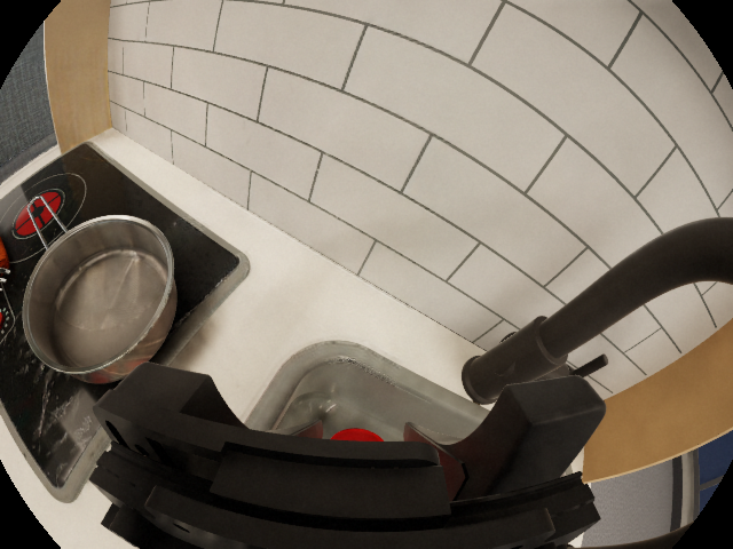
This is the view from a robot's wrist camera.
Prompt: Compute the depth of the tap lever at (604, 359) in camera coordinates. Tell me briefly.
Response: Roughly 120 millimetres from the viewpoint.

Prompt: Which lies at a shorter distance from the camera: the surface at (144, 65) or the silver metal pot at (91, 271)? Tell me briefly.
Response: Should be the silver metal pot at (91, 271).

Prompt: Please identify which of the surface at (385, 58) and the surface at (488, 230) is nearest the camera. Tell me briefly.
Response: Closer: the surface at (385, 58)

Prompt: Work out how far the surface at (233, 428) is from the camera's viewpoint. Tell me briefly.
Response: I'd estimate 33 millimetres.

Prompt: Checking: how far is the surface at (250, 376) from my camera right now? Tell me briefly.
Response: About 132 millimetres.

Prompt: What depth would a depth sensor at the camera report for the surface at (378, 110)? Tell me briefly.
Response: I'd estimate 120 millimetres.

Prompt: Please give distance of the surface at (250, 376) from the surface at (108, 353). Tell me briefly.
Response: That's roughly 82 millimetres.

